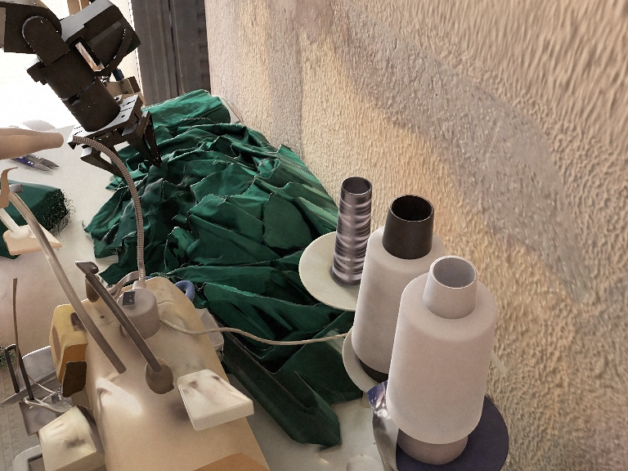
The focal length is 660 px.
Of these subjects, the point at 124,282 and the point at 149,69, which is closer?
the point at 124,282

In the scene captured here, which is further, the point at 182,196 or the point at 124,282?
the point at 182,196

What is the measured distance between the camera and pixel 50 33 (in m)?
0.77

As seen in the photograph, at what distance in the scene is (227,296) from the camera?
795 mm

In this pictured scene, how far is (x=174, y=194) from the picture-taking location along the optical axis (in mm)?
957

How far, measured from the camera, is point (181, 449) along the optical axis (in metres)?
0.52

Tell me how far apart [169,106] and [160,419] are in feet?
2.73

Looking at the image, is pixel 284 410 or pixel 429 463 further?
pixel 284 410

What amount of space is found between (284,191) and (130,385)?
16.89 inches

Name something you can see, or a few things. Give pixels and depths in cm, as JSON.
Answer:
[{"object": "white thread cone", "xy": [432, 422], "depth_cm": 50.6}, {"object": "beige cord", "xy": [331, 338], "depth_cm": 76.4}, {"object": "cream overlock sewing machine", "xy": [150, 407], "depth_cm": 54.6}]

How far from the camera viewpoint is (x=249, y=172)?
0.96m

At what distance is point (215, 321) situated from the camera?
30.14 inches

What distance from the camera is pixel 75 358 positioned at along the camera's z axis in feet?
1.99

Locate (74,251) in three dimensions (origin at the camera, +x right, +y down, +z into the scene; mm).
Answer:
(-365, 24, 1001)

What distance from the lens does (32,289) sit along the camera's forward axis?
3.081ft

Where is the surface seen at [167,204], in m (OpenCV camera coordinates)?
(-0.212, -0.045, 0.949)

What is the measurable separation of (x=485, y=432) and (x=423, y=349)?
0.562 ft

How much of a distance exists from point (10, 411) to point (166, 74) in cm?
164.2
